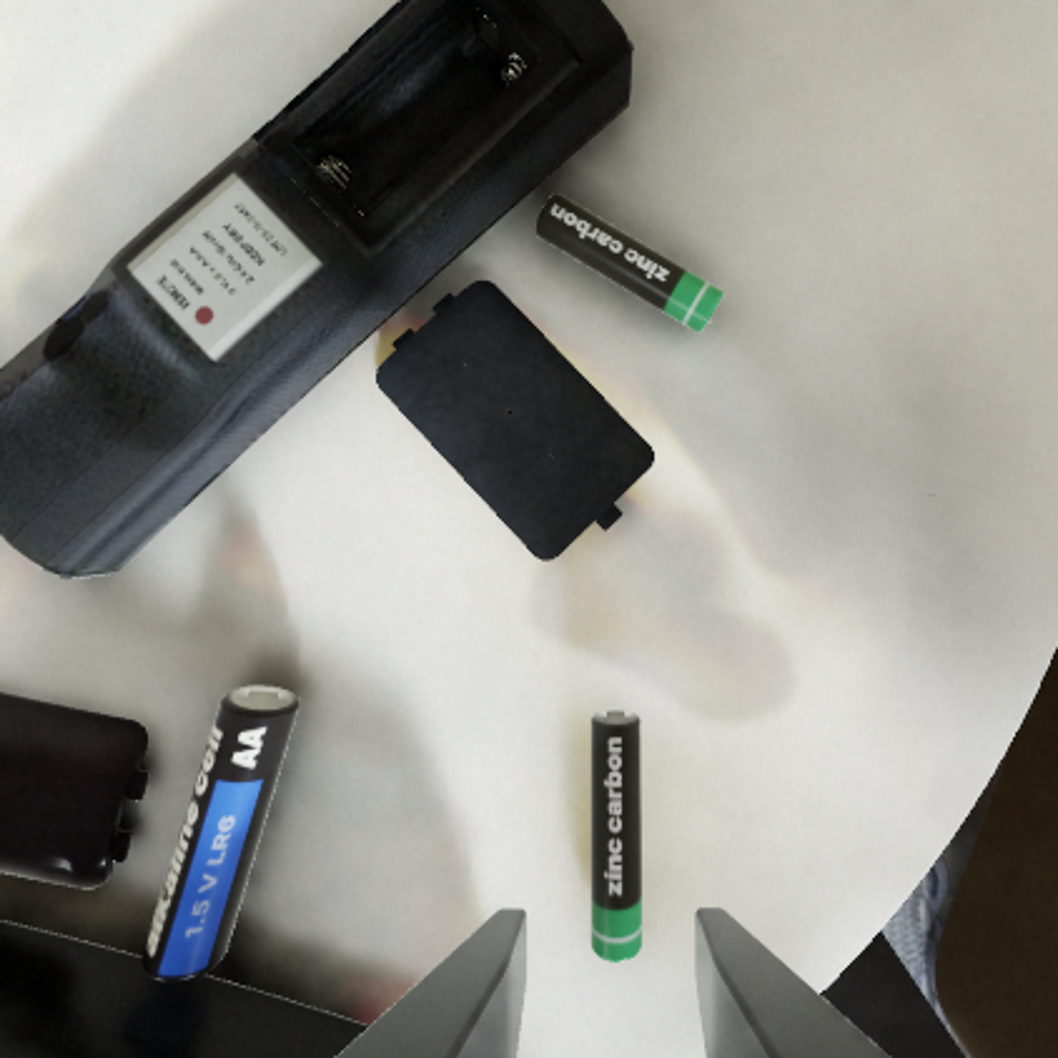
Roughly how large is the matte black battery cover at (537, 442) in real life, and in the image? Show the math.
True size: about 6.1 cm
Edges: (423, 325), (614, 522)
Size in the image = sqrt((614 - 423)^2 + (522 - 325)^2) = 274 px
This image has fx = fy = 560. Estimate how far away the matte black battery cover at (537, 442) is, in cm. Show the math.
Depth = focal length * true size / size in the image = 560 * 6.1 / 274 = 12.5 cm
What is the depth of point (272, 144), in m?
0.112
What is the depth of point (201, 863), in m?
0.103
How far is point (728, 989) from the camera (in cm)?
6.0
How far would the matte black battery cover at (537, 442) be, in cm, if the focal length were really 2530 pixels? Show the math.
Depth = focal length * true size / size in the image = 2530 * 6.1 / 274 = 56.3 cm
